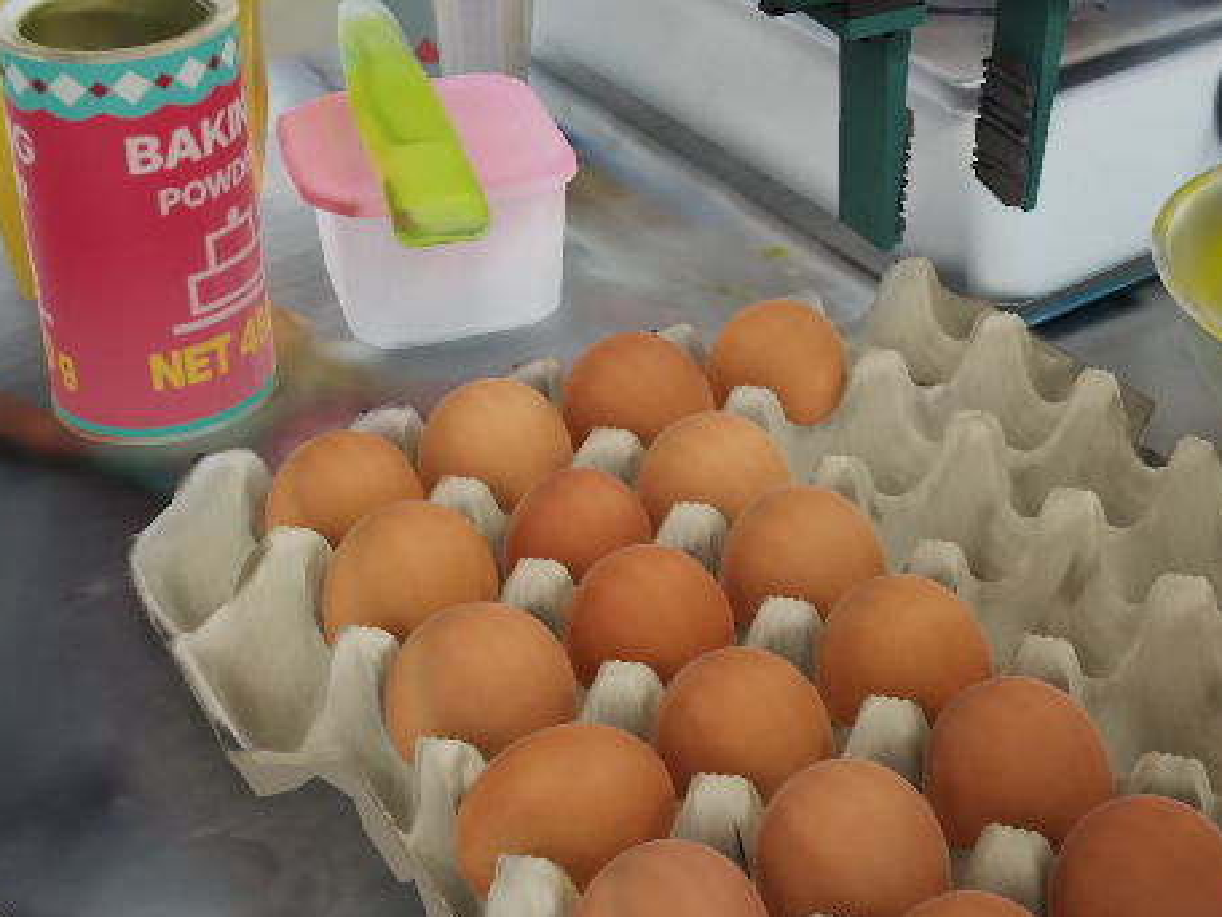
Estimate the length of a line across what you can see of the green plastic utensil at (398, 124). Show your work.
Real span ≈ 3.1 cm
Edge pixels: (362, 137), (444, 109)
Span in pixels = √((444 − 362)² + (137 − 109)²) = 87 px
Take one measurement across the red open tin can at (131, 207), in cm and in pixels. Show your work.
Real span ≈ 7.0 cm
Edge pixels: (24, 223), (253, 190)
Span in pixels = √((253 − 24)² + (223 − 190)²) = 231 px
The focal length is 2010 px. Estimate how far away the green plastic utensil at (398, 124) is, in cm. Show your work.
Depth = focal length × real span ÷ span in pixels = 2010 × 3.1 ÷ 87 = 71.6 cm
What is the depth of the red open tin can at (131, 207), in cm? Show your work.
Depth = focal length × real span ÷ span in pixels = 2010 × 7.0 ÷ 231 = 60.9 cm
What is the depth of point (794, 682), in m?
0.489
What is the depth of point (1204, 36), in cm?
76.1
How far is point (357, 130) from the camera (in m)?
0.735
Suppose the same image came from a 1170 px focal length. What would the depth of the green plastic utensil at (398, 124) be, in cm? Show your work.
Depth = focal length × real span ÷ span in pixels = 1170 × 3.1 ÷ 87 = 41.7 cm
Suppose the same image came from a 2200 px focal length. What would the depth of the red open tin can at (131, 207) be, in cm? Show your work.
Depth = focal length × real span ÷ span in pixels = 2200 × 7.0 ÷ 231 = 66.7 cm
